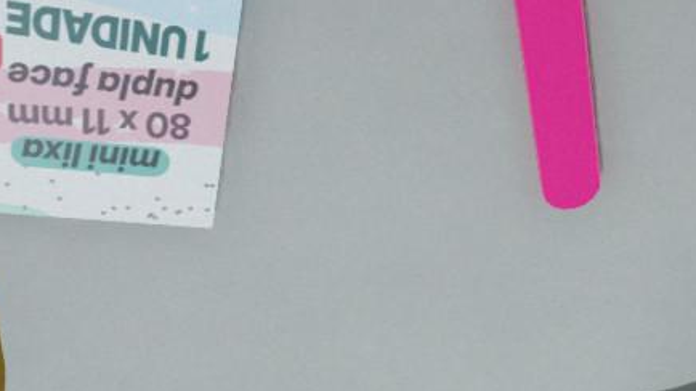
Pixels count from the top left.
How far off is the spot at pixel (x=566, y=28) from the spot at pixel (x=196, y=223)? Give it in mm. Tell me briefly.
About 67 mm apart.
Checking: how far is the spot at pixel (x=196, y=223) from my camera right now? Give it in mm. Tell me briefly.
I'd estimate 188 mm.
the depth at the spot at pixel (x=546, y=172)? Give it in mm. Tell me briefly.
The camera is 187 mm from the spot at pixel (x=546, y=172).
